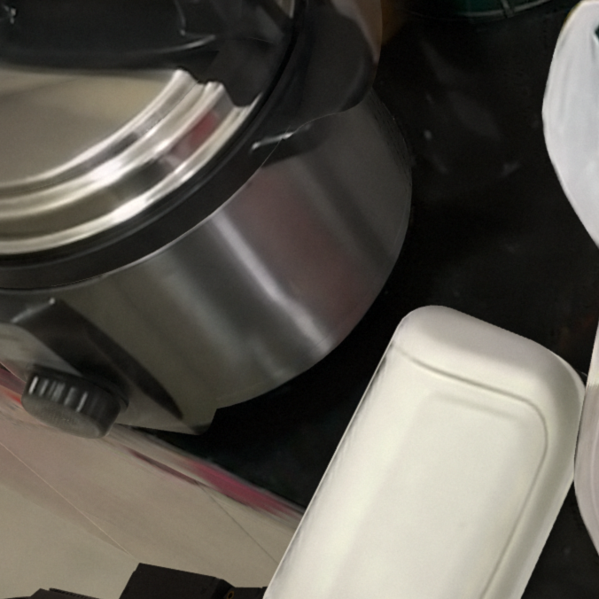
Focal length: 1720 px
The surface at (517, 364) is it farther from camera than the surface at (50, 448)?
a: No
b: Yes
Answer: a
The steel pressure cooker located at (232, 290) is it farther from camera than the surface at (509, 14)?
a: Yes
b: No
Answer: b
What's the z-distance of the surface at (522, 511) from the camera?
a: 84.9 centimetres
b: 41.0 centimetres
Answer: a
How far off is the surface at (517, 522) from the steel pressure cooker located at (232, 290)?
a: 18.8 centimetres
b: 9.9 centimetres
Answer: a
